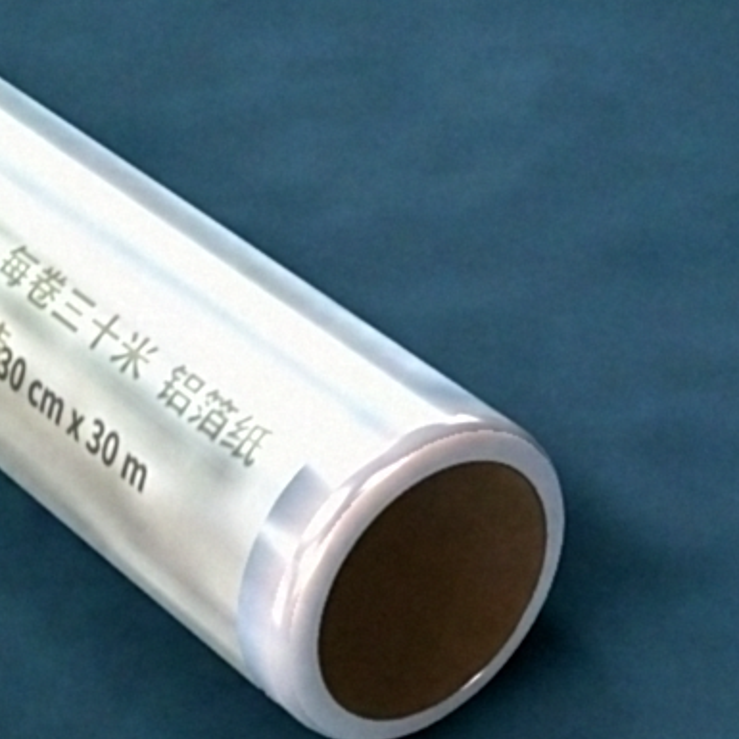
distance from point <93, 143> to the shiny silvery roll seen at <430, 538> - 2.7 in.
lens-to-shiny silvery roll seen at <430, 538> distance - 11.6 in.
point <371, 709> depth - 10.9 in.
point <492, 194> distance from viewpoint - 13.9 in.
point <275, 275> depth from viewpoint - 11.6 in.
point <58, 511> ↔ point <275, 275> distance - 1.4 in.
